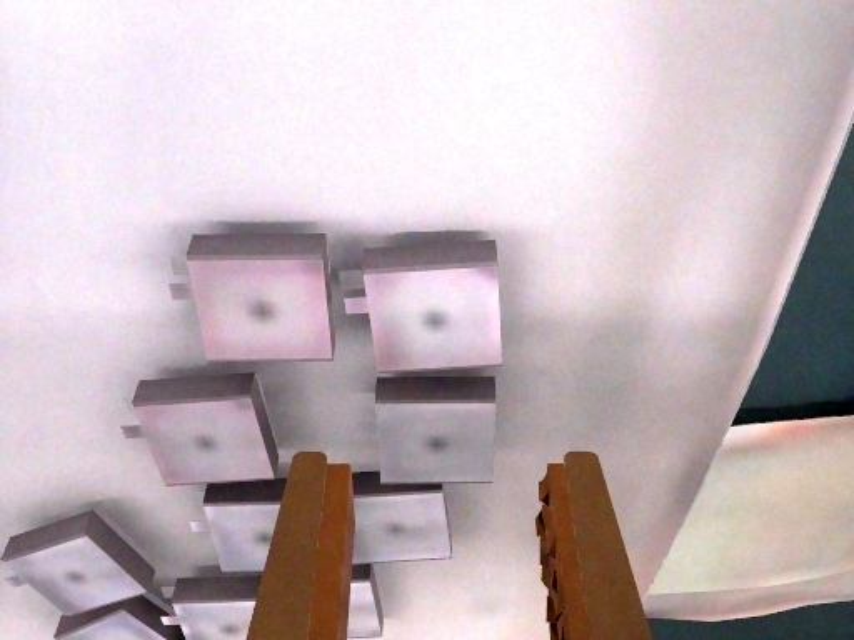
Prompt: Pixel x=627, y=175 — depth? [inches] No need to be exact.
Response: 5

Prompt: Left or right of the claw is pixel x=627, y=175?
Response: right

Prompt: Left/right offset of pixel x=29, y=619 with respect to the end effector? [inches] No need to be exact. Count left as positive.
Response: 3

